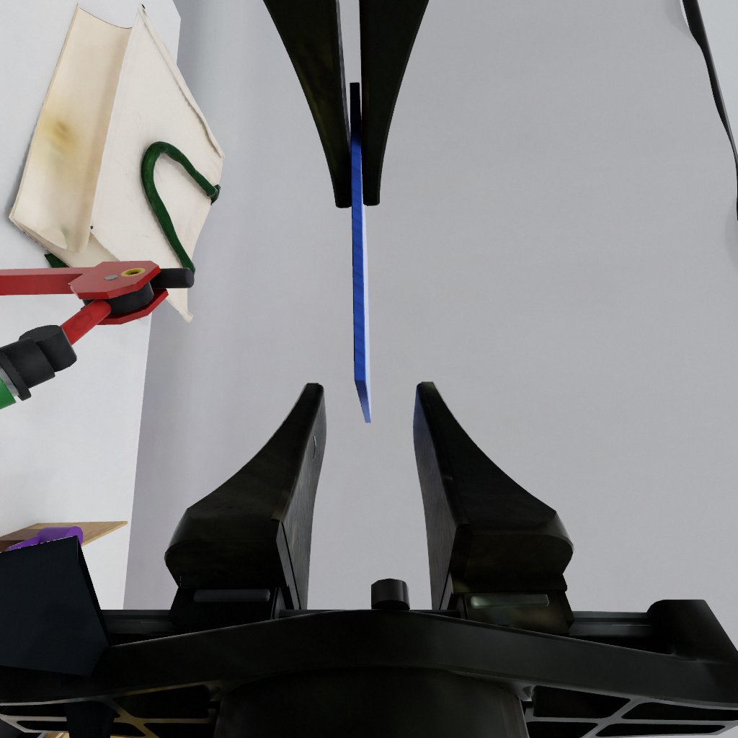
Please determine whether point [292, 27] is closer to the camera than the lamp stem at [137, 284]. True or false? true
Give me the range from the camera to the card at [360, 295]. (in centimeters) 13 centimeters
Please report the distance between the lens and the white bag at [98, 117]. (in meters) 0.47 meters
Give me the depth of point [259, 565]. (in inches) 3 inches
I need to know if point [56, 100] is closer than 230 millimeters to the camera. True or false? false
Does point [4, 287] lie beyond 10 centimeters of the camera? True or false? true
